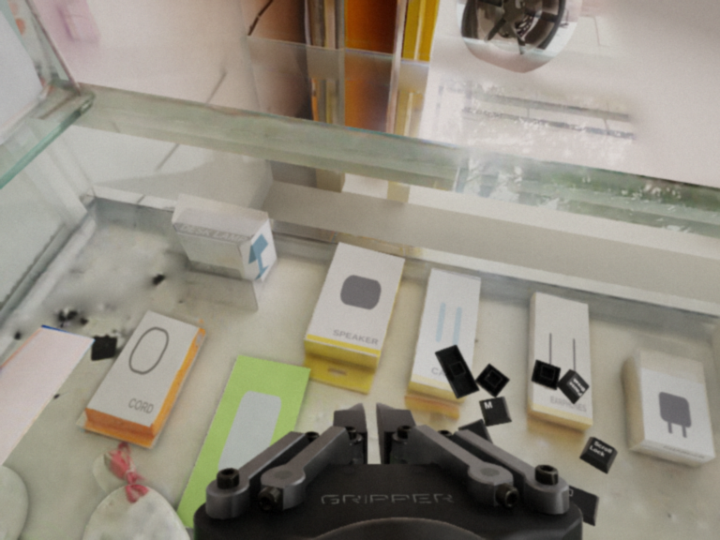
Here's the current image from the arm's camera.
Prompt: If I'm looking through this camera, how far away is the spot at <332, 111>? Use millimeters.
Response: about 1391 millimeters

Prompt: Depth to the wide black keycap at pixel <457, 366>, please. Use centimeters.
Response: about 33.6 centimeters

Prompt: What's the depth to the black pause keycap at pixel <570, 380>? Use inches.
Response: about 12.9 inches

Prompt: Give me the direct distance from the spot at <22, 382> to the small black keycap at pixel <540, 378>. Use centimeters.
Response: about 36.4 centimeters

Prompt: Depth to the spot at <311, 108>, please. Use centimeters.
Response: about 140.0 centimeters

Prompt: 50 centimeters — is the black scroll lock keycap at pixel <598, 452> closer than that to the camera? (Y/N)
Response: Y

